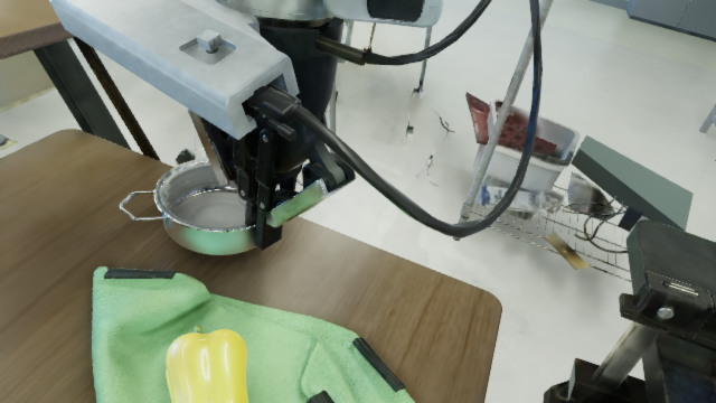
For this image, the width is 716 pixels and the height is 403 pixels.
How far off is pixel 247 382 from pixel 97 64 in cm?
32.7

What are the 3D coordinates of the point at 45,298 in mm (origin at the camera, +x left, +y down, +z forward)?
(211, 65, 356)

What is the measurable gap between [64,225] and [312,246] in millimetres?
196

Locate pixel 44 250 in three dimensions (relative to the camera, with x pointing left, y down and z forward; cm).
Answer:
(23.2, 3.6, 39.0)

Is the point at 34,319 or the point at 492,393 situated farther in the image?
the point at 492,393

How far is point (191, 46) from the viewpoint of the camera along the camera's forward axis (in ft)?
0.749

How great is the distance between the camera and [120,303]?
13.51 inches

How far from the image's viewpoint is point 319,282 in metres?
0.418

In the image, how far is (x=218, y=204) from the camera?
1.463 ft

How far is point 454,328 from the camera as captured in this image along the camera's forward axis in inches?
15.99

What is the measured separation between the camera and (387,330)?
1.284 ft

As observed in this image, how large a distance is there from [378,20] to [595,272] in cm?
163.6

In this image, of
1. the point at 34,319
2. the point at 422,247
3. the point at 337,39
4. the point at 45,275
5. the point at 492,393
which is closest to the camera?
the point at 337,39

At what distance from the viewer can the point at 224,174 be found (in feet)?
1.226

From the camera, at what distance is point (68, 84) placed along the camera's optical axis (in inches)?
20.08

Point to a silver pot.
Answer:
[205, 221]

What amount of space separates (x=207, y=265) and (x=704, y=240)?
40.7 cm

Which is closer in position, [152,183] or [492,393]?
[152,183]
